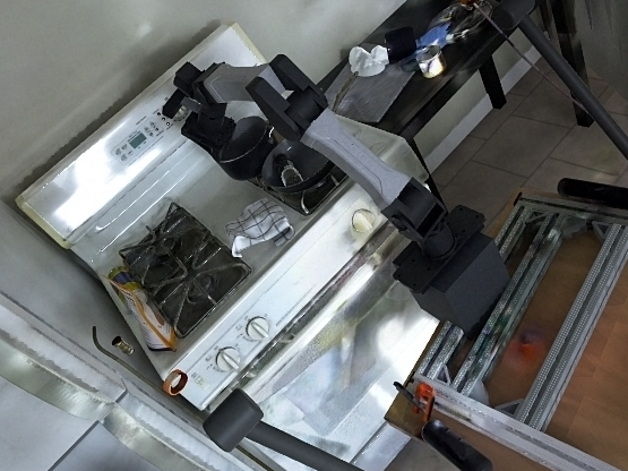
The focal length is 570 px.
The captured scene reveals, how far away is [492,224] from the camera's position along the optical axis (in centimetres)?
222.6

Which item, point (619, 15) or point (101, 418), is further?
point (619, 15)

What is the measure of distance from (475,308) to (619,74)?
166.0 centimetres

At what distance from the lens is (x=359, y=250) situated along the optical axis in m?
1.362

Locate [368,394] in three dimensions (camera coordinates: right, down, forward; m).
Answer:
(0.149, 0.434, 1.575)

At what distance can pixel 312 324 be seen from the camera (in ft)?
4.193

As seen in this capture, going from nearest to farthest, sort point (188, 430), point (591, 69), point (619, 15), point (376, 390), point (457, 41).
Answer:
1. point (188, 430)
2. point (376, 390)
3. point (457, 41)
4. point (619, 15)
5. point (591, 69)

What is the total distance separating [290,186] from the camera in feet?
4.214

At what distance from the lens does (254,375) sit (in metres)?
1.304

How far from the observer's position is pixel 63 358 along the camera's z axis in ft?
3.104

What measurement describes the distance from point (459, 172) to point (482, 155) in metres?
0.127

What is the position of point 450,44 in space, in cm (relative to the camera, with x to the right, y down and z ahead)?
(44.4, -61.9, 181.0)

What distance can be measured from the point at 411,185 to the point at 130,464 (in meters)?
0.749

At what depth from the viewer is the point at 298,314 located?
1325 mm

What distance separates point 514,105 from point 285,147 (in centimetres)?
158.8

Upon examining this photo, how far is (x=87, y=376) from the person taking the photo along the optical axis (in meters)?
0.983

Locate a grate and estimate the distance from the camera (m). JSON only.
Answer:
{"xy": [239, 283], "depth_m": 1.273}

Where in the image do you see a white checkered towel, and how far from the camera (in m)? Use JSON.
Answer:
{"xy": [273, 221], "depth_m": 1.280}

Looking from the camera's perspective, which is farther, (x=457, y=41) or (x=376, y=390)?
(x=457, y=41)
